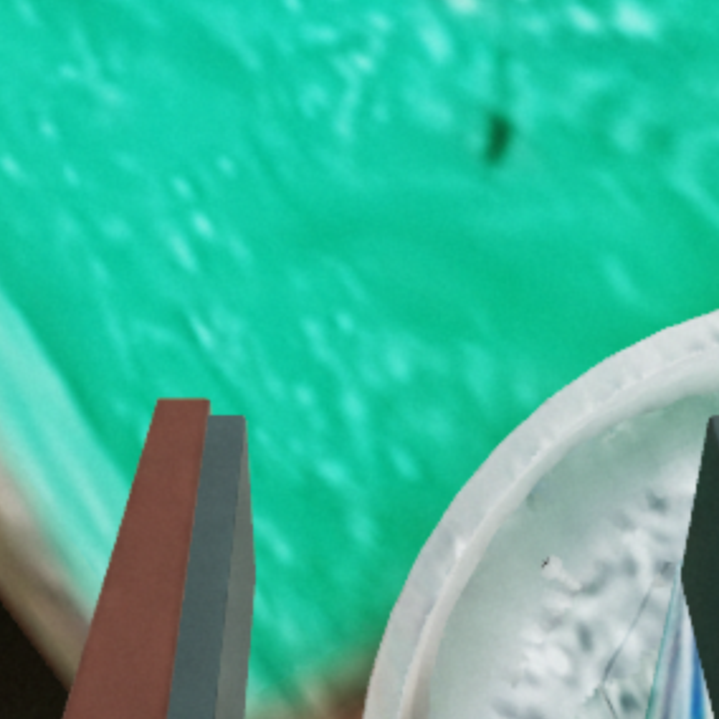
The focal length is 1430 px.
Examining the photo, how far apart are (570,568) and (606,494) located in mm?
13

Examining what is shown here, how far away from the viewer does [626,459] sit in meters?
0.240

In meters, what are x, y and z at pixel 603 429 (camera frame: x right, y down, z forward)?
(0.041, 0.012, 0.241)

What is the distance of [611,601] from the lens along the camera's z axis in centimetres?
23.8

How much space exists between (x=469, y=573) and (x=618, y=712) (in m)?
0.033

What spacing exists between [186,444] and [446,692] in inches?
5.43

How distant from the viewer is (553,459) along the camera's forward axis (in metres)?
0.238

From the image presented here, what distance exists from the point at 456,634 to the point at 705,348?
0.215 ft

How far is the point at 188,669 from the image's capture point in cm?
9.6

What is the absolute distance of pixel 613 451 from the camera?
0.786 feet

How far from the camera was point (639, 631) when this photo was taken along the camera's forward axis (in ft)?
0.778

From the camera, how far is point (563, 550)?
0.238m

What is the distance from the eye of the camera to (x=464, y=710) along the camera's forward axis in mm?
238

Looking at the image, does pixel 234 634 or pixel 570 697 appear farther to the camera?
pixel 570 697

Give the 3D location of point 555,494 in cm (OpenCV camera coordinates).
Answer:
(3.3, 2.2, 23.9)

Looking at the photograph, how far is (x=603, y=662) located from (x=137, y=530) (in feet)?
0.487

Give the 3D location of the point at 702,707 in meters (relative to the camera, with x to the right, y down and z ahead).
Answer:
(0.055, 0.056, 0.234)

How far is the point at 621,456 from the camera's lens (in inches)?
9.45
